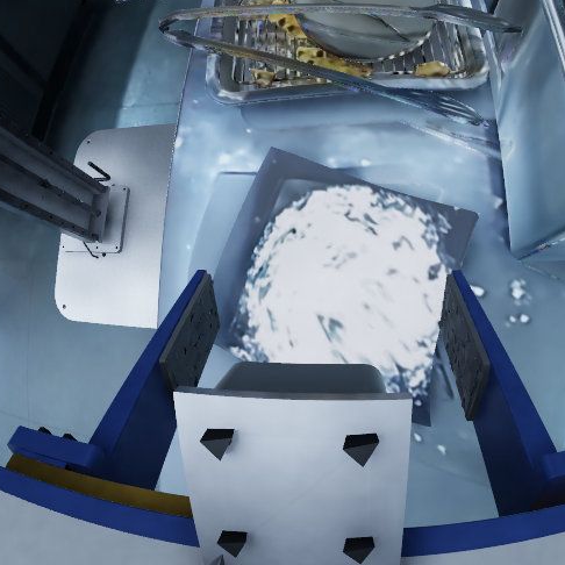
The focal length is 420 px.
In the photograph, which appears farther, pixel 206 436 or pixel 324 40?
pixel 324 40

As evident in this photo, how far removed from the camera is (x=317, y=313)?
0.334 meters

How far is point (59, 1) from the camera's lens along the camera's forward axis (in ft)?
3.850

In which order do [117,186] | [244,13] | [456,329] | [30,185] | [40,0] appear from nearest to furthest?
[456,329], [244,13], [30,185], [117,186], [40,0]

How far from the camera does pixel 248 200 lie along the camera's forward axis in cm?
37.3

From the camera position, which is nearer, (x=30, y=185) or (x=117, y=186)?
(x=30, y=185)

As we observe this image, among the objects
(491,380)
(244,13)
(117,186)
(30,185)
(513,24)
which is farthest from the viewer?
(117,186)

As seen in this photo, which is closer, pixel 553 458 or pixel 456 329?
pixel 553 458

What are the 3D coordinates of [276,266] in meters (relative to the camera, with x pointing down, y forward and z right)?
(-0.013, 0.355, -0.005)

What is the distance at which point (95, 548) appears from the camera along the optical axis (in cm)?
5.8

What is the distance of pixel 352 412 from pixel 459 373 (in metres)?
0.095

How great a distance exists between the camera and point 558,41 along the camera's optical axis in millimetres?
204

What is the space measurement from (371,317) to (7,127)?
68.0 cm

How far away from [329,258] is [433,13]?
233mm

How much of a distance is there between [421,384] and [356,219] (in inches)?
6.06

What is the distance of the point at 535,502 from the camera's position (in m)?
0.069

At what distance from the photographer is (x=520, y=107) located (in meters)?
0.298

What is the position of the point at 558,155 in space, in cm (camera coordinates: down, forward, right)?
(-8.9, 24.0, 19.6)

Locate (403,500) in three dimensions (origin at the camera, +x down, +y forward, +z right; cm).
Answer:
(2.7, 4.4, 1.4)

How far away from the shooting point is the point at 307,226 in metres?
0.358

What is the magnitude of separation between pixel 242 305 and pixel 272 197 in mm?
100

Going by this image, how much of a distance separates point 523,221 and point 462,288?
23.6 cm

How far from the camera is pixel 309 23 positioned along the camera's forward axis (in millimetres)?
344
